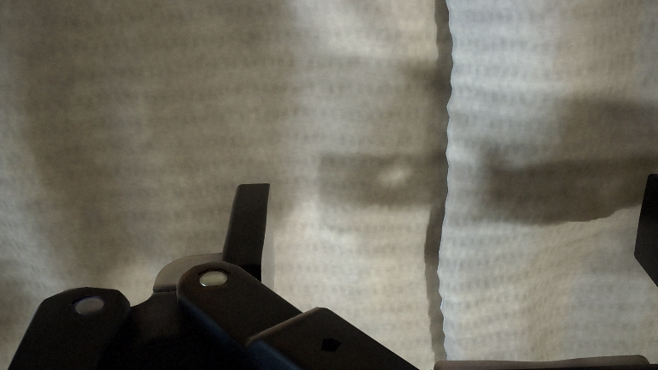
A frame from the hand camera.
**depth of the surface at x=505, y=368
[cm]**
Around 10.2 cm.

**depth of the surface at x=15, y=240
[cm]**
Around 18.5 cm.

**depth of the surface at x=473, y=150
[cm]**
Around 17.0 cm.

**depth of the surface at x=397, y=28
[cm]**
Around 16.7 cm.

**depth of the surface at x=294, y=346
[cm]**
Around 9.5 cm.

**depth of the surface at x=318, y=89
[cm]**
Around 17.5 cm.

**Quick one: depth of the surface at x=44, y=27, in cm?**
Around 16.0 cm.

